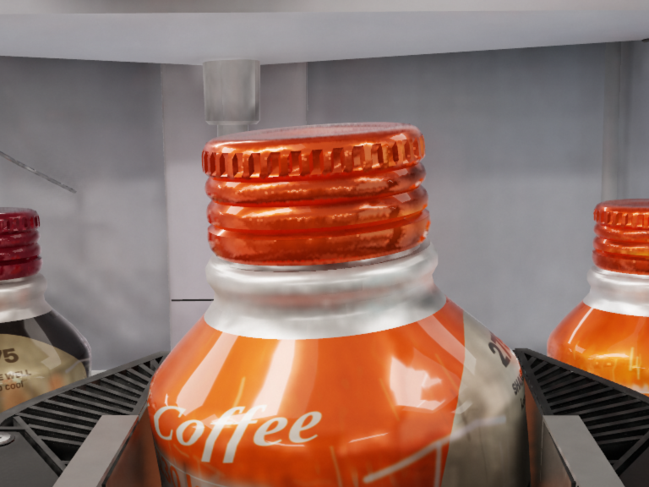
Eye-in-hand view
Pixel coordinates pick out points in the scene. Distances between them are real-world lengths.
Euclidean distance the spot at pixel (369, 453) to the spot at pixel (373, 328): 2.0 cm
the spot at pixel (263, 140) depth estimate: 15.0 cm
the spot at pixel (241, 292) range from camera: 15.4 cm
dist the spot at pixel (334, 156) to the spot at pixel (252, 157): 1.3 cm
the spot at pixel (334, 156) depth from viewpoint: 14.7 cm
